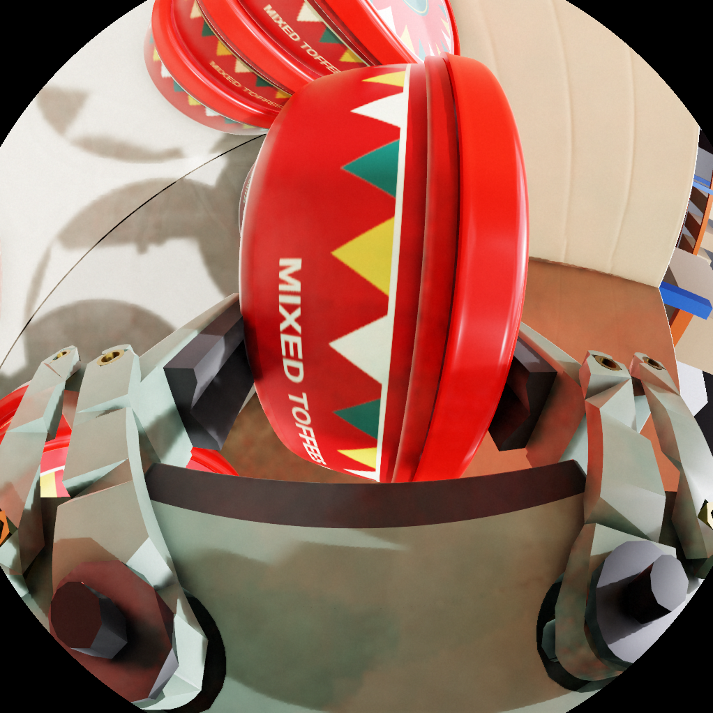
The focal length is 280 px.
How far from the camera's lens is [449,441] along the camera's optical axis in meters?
0.063

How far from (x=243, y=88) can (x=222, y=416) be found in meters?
0.223

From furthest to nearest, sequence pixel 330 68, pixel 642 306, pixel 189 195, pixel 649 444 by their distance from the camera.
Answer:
pixel 642 306
pixel 189 195
pixel 330 68
pixel 649 444

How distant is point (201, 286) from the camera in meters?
0.239

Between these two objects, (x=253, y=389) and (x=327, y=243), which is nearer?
(x=327, y=243)

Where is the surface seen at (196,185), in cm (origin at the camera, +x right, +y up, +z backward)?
(-14.7, 15.7, -20.0)

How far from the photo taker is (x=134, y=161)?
0.144 metres

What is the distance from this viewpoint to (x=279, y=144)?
0.058m

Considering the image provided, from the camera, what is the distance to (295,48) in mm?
94

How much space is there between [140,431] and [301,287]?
0.144 ft

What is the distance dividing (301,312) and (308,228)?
0.019 metres

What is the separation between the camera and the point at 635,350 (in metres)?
0.205

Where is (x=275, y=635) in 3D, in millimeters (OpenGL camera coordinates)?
(-6, -19, -12)

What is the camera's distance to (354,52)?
95mm

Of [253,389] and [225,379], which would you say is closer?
[225,379]

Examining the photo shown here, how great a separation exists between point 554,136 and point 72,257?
47.0 centimetres

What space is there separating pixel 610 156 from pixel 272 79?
1.108 ft

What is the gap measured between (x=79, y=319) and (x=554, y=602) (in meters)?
0.277

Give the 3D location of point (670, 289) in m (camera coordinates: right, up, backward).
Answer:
(1.579, 0.338, -0.766)

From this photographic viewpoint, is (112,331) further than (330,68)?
Yes

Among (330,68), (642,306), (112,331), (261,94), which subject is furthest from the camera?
(642,306)

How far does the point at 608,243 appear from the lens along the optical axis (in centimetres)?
24.3

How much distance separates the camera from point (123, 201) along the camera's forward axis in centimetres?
15.1
